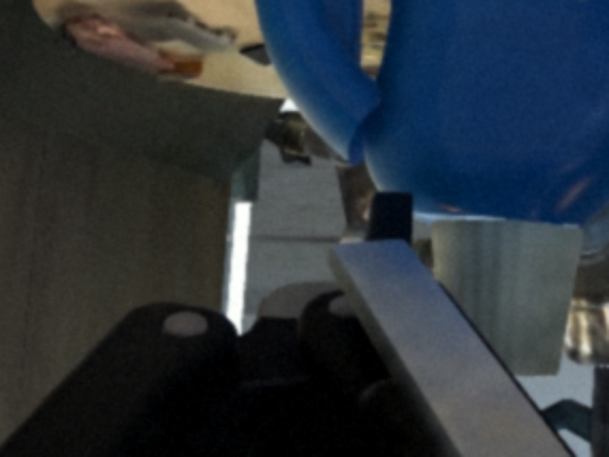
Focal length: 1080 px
### What's the distance to point (308, 43) from the camera position?
17.0 centimeters

### What is the true 3D distance from point (368, 129) to point (488, 323)?
3.6 centimeters

### Please give distance of point (558, 332) from point (503, 3).
5.2 centimeters

### What depth does the camera see point (503, 3) at?
16.2 centimeters

### Would you say point (558, 332) is behind point (516, 436), depth-wise, from the camera's view? (Y/N)
Y

### I'd like the distance from the camera to point (392, 86).
16.8 centimeters

### Kindly provide the distance between point (392, 86) and point (308, 43).
1.5 centimeters

